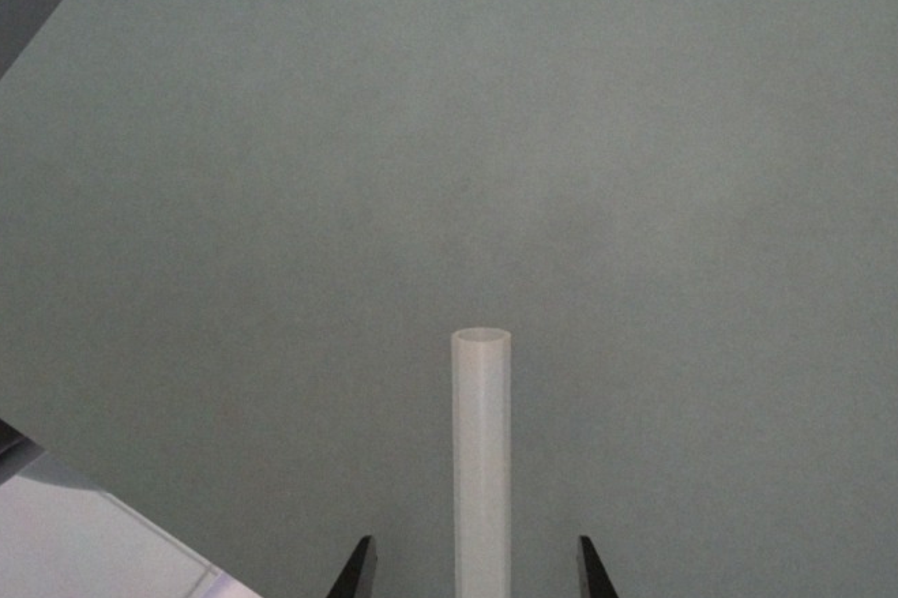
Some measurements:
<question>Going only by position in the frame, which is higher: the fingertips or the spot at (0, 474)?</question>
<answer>the spot at (0, 474)</answer>
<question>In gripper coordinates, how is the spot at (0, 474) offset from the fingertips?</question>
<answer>30.9 cm left, 18.1 cm down and 19.3 cm forward</answer>
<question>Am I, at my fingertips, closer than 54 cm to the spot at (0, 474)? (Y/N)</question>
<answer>Y</answer>
